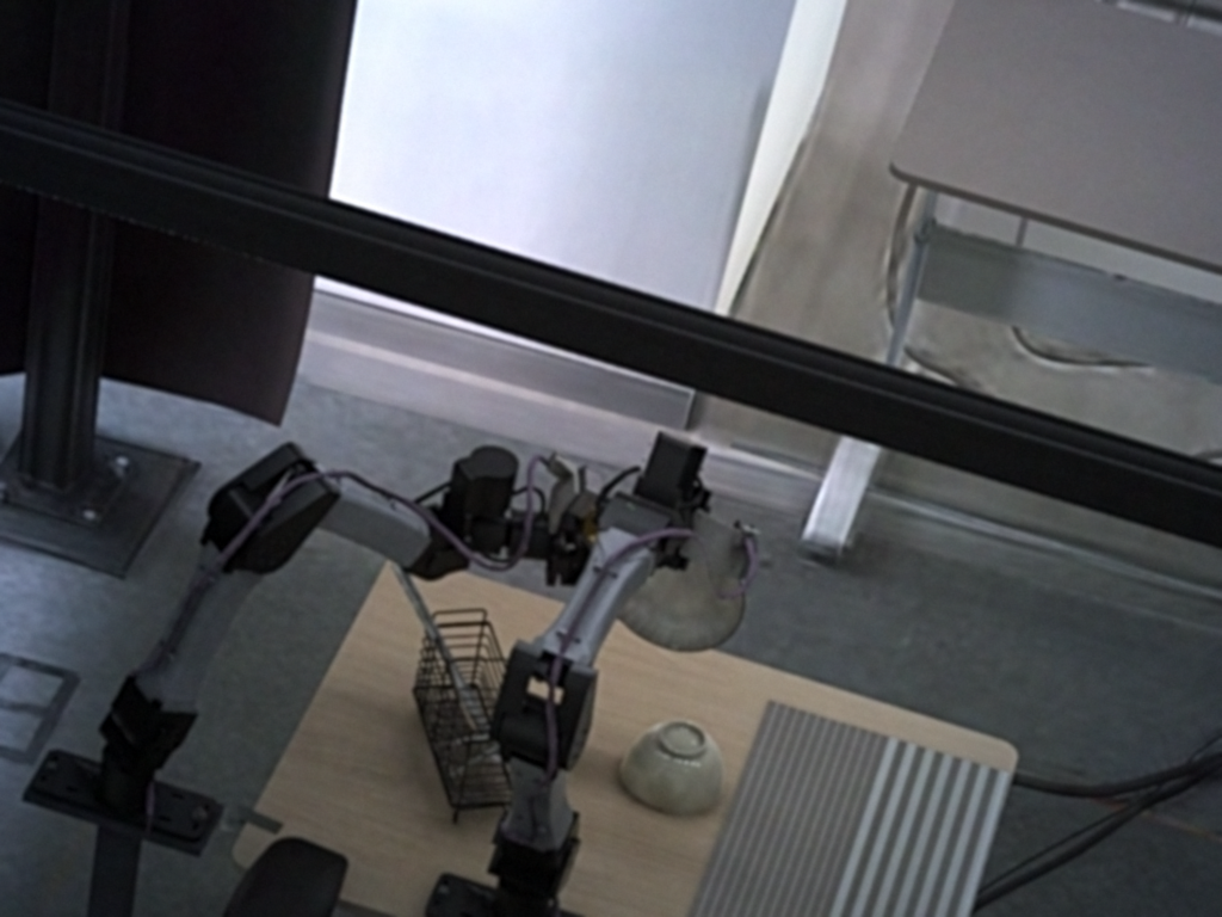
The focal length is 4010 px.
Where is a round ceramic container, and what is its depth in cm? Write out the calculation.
Position in the image: (684, 758)
Opposite edges: (640, 735), (712, 806)
Size in pixels = √((712 - 640)² + (806 - 735)²) = 101 px
Real size ≈ 11.6 cm
Depth = focal length · real size / size in pixels = 4010 · 11.6 / 101 = 460.6 cm
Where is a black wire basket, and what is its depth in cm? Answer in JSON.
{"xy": [449, 748], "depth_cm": 451.1}
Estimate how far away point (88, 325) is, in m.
5.663
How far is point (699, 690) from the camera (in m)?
4.778
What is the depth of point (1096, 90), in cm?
571.6
